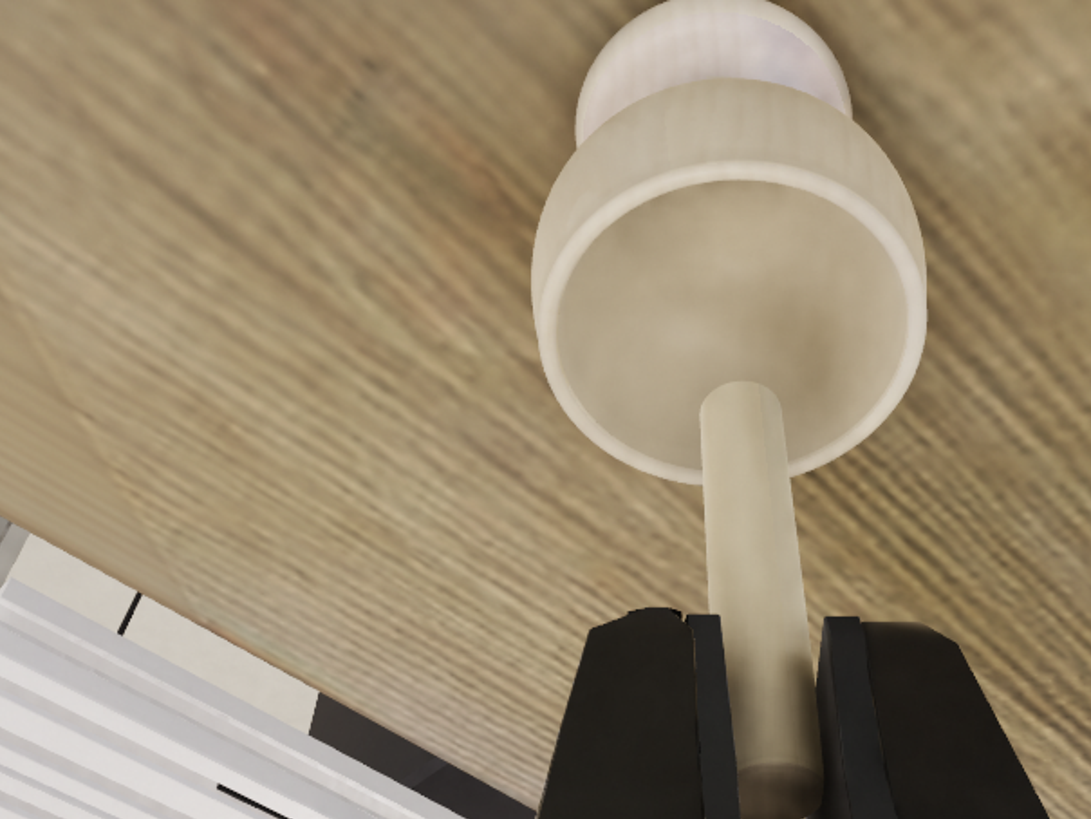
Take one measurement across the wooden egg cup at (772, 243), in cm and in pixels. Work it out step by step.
True span ~ 4.5 cm
Edge pixels: (534, 243), (923, 243)
Apparent span = 923 - 534 = 389 px
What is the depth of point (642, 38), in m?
0.178
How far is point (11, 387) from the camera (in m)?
0.227
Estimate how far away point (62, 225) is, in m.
0.205
